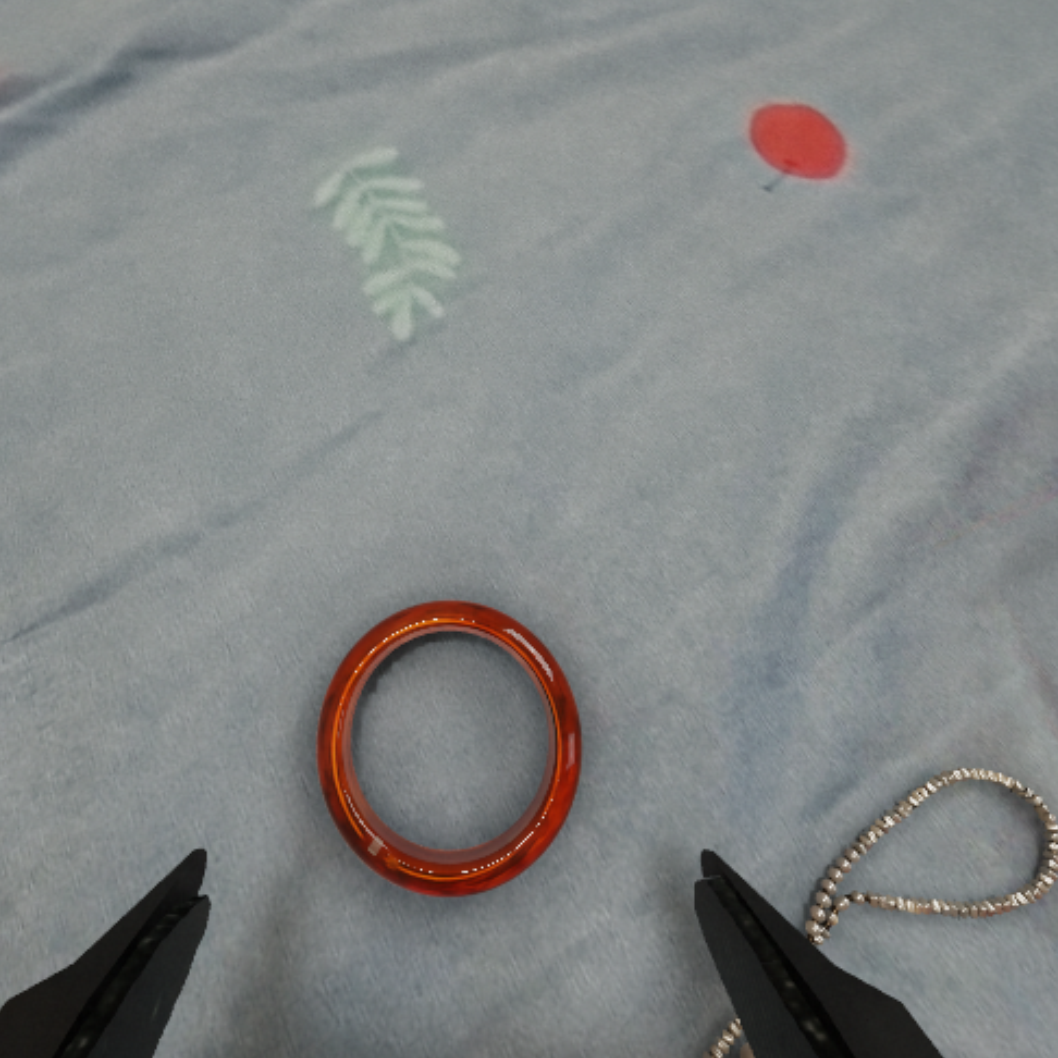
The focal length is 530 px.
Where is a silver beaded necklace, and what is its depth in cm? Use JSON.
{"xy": [1046, 871], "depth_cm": 14.8}
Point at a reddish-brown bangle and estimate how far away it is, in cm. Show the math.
Pixel: (419, 867)
Opposite edges: (316, 748), (582, 748)
Size in pixels = 582 - 316 = 266 px
Real size ~ 7.5 cm
Distance = focal length * real size / size in pixels = 530 * 7.5 / 266 = 14.9 cm
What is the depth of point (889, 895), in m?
0.148
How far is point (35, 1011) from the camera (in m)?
0.071
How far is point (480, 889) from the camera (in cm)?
13.8
